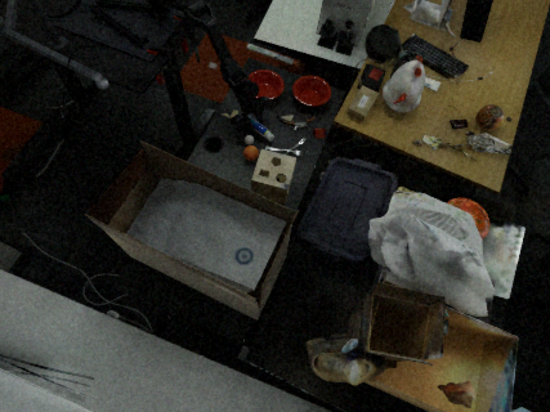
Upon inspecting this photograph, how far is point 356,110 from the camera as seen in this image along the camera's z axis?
1.607 meters

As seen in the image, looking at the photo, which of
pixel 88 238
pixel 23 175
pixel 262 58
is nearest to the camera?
pixel 88 238

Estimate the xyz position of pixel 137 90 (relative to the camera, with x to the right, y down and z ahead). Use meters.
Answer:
(-0.535, -0.447, 1.438)

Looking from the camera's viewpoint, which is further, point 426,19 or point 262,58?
point 262,58

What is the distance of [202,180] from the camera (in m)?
1.160

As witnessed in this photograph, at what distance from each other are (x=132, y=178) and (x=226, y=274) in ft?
1.346

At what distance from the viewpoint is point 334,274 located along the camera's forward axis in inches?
50.71

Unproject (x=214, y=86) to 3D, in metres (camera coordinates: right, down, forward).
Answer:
(-0.431, -0.848, 2.633)

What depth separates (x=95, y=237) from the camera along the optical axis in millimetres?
2129

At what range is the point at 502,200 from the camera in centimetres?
237.9

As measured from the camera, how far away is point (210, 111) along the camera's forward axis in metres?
2.436

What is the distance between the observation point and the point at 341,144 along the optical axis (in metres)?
2.489

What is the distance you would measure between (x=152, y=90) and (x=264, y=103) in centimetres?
142.6

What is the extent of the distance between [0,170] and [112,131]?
2.255 ft

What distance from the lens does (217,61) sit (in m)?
2.735

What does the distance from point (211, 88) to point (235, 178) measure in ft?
4.473

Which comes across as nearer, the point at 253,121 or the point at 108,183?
the point at 253,121

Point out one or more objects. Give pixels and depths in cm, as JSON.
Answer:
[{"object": "dark bin lid", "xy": [339, 207], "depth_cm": 133.3}, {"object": "large cardboard box", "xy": [120, 197], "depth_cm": 110.9}, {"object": "white crumpled packaging", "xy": [434, 262], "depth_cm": 111.8}]
